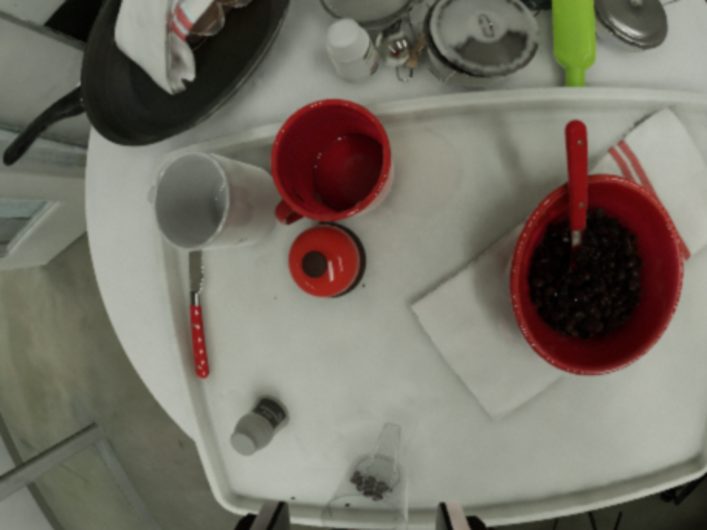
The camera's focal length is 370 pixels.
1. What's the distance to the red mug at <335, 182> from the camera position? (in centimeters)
33.5
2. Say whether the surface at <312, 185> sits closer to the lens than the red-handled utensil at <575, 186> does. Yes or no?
no
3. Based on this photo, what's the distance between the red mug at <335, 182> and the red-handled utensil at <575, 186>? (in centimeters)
20.8
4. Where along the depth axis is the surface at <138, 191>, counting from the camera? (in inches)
15.7
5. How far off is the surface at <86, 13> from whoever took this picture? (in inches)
18.8
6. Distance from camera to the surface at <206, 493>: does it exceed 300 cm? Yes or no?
no
